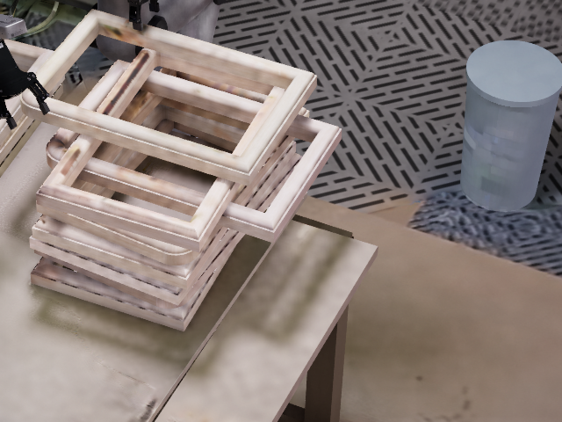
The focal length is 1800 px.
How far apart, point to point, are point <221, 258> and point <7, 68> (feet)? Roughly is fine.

2 ft

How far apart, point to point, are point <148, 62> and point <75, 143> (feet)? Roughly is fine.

1 ft

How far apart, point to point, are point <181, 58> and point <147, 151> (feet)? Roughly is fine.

1 ft

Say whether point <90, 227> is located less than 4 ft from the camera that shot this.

No

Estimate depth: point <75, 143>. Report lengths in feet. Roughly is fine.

11 ft

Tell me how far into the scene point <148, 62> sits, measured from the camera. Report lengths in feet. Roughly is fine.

11 ft

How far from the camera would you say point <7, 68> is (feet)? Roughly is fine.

11 ft

